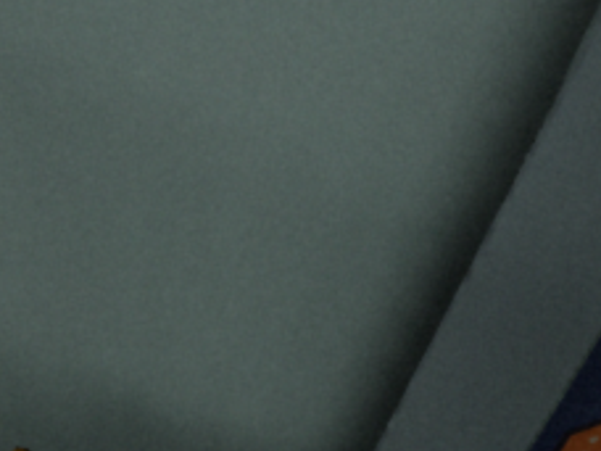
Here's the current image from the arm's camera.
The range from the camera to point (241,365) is 5.8 inches.
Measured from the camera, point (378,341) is 5.9 inches away.
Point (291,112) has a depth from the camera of 5.3 inches.
